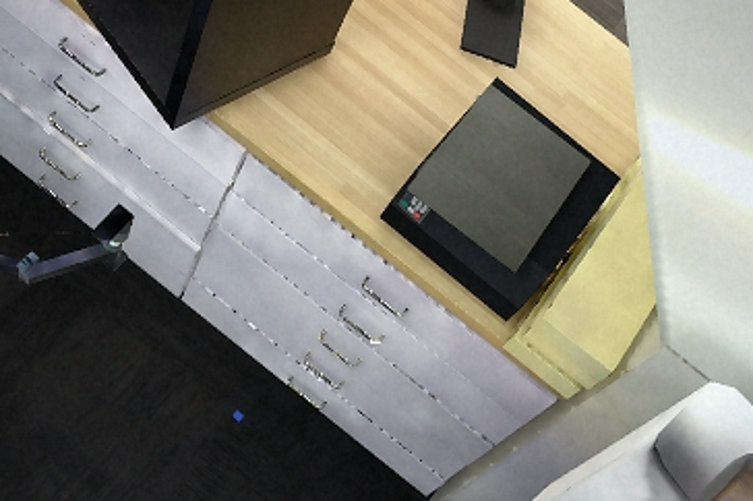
Query: What's the actual width of the dark grey slab near (497, 150)? [m]
Result: Approx. 0.25 meters.
Query: Report the depth value at the counter drawer near (509, 375). [m]
Result: Approx. 2.32 meters.
Query: What depth does the camera see the dark grey slab near (497, 150) at? [m]
Result: Approx. 2.24 meters.
